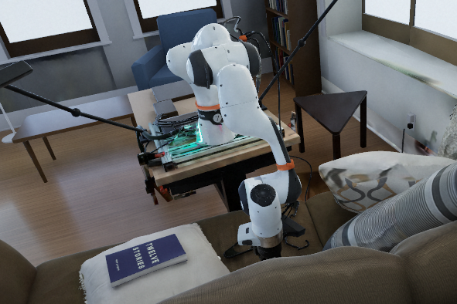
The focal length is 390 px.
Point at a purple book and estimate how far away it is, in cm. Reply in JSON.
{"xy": [149, 257], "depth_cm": 121.2}
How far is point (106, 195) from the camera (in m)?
2.85
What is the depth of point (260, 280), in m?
0.78
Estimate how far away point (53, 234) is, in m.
2.52
